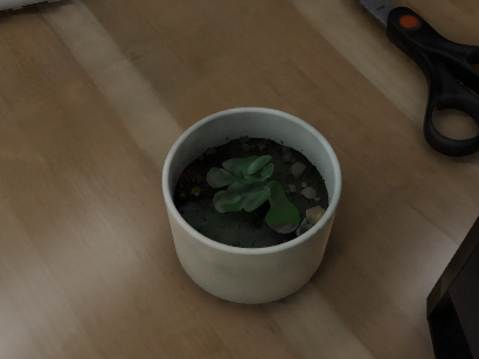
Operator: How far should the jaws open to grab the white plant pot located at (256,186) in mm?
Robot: 75 millimeters wide.
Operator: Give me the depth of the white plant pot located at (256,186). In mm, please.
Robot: I'd say 355 millimeters.
